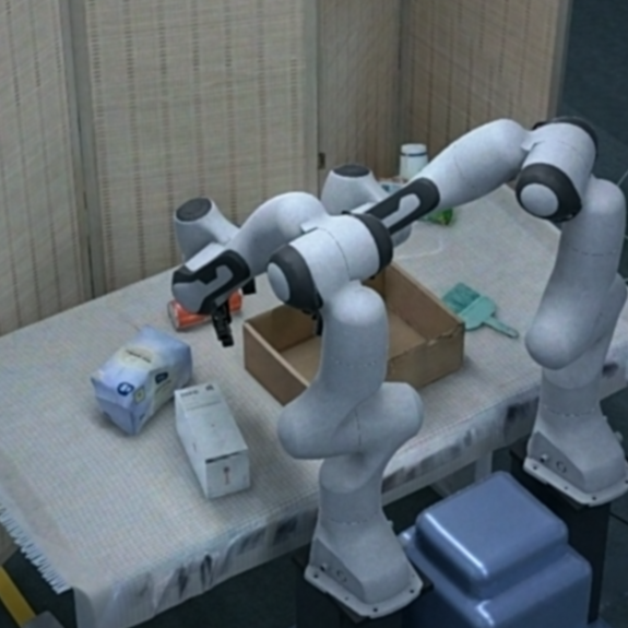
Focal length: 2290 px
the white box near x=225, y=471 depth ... 4.3 metres
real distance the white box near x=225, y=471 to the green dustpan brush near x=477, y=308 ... 0.7 metres
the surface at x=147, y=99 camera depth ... 4.8 metres
